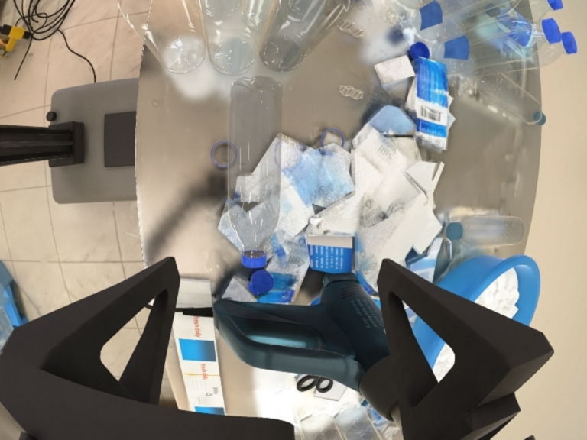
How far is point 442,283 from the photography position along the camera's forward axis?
1.376ft

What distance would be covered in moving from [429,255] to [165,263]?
0.411 meters

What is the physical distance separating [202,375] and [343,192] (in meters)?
0.342

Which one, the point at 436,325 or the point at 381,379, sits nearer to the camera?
the point at 436,325

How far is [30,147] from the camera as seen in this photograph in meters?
0.500

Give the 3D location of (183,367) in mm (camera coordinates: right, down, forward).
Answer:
(-166, 222, 357)

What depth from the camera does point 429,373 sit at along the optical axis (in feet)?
0.283

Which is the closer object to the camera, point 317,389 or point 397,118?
point 397,118

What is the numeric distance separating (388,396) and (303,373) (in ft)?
0.298

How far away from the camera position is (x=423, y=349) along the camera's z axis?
15.34 inches

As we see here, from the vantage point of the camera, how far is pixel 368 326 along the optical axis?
0.842ft

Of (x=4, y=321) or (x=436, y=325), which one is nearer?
(x=436, y=325)

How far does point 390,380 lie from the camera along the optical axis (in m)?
0.191

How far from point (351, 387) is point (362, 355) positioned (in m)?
0.034

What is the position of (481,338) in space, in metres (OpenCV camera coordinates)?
(0.044, 0.028, 0.050)

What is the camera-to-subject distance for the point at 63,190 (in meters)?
0.823

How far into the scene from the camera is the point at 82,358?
1.89 inches

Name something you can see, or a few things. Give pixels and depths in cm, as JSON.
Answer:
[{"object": "dark teal heat gun", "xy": [343, 320], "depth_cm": 28.2}, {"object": "blue printed label", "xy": [432, 115], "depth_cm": 34.4}, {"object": "clear water bottle", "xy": [257, 106], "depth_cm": 25.0}, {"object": "white label scraps", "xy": [371, 214], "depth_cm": 35.4}]
